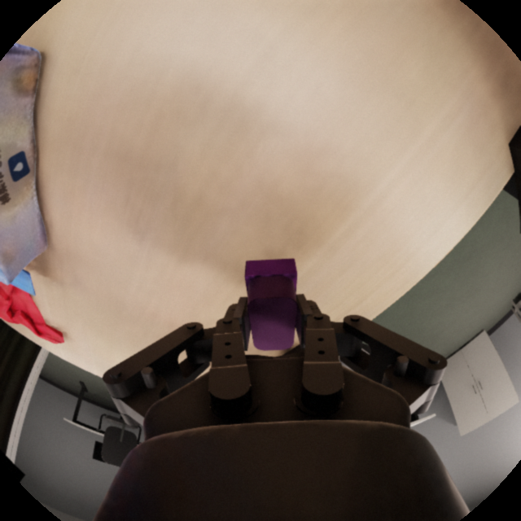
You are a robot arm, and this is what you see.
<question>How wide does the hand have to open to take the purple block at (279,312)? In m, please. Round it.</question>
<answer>0.03</answer>
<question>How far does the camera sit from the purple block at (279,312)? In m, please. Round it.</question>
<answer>0.13</answer>
